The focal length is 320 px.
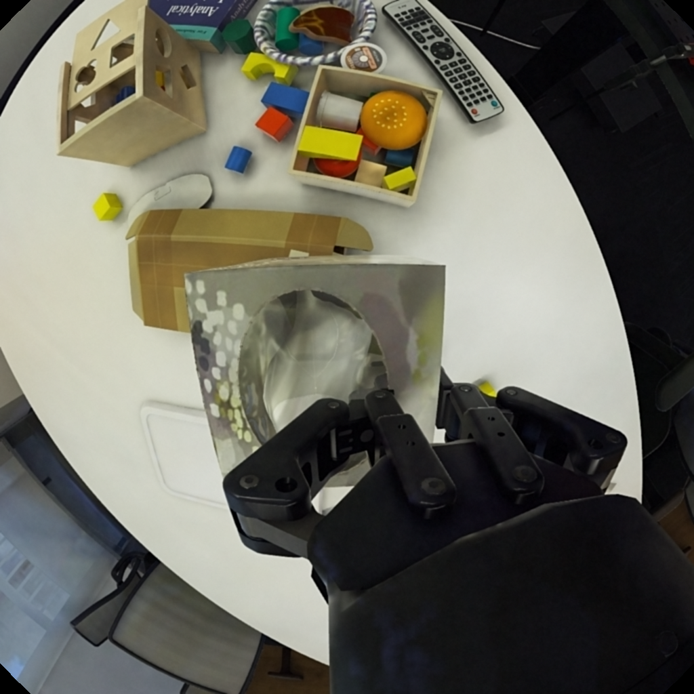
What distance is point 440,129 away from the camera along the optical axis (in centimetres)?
31.4

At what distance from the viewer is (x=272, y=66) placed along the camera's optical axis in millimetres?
274

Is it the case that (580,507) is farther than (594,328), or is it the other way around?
(594,328)

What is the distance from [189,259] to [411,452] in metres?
0.338

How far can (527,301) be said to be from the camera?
37.5 centimetres

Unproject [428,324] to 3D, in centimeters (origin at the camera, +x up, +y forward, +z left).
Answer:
(0.9, 12.5, -3.2)

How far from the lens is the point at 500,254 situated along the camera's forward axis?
359 millimetres

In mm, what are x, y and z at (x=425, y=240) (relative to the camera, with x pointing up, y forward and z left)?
(126, 361, -93)

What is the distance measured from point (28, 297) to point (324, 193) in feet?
2.053

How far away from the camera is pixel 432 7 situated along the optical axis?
0.248 m

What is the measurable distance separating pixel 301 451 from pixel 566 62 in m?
0.701

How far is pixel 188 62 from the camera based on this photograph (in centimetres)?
25.9

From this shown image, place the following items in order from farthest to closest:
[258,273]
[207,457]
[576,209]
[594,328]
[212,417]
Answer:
[207,457]
[594,328]
[576,209]
[212,417]
[258,273]

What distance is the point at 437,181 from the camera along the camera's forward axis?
337mm

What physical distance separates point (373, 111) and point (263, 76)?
6.68 inches

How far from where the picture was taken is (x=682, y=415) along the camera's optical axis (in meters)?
0.650

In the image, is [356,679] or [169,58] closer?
[356,679]
